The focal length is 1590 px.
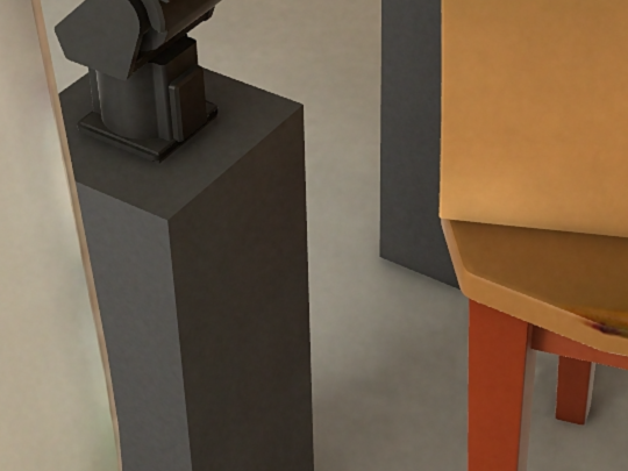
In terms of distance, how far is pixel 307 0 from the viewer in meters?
1.916

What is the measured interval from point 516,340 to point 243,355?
209mm

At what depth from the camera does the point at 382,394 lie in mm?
1399

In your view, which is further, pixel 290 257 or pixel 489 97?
pixel 290 257

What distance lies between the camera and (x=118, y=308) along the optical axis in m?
1.000

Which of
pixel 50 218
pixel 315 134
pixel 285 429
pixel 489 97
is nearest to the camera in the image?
pixel 50 218

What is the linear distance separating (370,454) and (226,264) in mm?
400

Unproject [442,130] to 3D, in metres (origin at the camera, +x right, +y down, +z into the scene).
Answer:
(0.072, -0.059, 0.889)

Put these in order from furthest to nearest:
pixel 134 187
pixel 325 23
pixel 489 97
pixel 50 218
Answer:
1. pixel 325 23
2. pixel 134 187
3. pixel 489 97
4. pixel 50 218

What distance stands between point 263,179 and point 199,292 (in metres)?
0.082

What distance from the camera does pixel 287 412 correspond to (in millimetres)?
1149

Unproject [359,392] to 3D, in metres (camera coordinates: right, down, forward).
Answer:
(0.041, 0.138, 1.402)

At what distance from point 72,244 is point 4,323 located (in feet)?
0.101

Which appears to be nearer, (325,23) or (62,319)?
(62,319)

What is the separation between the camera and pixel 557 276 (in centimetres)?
88.6

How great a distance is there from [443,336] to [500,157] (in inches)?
22.76

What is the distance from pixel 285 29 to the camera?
6.125 ft

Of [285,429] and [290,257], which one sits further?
[285,429]

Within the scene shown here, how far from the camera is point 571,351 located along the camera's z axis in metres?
0.942

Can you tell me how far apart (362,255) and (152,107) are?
0.616 metres

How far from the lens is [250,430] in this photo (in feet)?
3.634

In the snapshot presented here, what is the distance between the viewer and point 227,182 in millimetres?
963

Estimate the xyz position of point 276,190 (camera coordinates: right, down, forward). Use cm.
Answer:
(-2.4, -2.9, 101.8)
